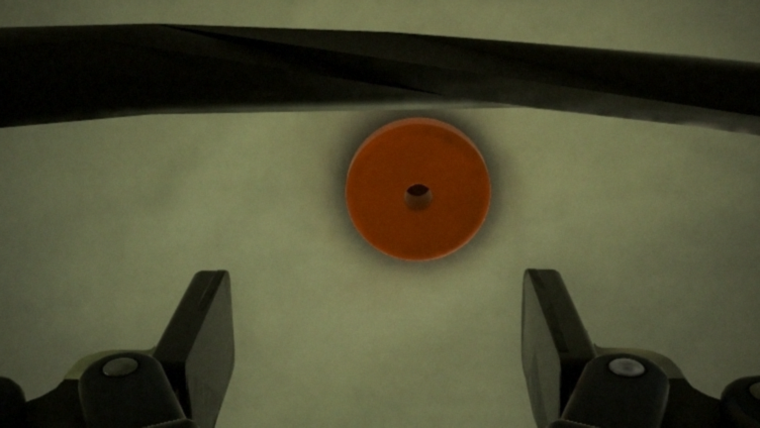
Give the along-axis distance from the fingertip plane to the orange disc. About 5.3 cm
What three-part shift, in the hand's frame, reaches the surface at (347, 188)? Left: 0.8 cm, up: 0.7 cm, forward: 5.4 cm
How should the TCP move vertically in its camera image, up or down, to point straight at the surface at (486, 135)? Up
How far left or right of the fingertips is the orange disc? Right: 1.2 cm
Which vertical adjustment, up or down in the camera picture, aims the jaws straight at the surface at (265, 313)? Down
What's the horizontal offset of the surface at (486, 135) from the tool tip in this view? Right: 2.8 cm
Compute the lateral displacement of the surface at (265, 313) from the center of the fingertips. Left: 3.2 cm
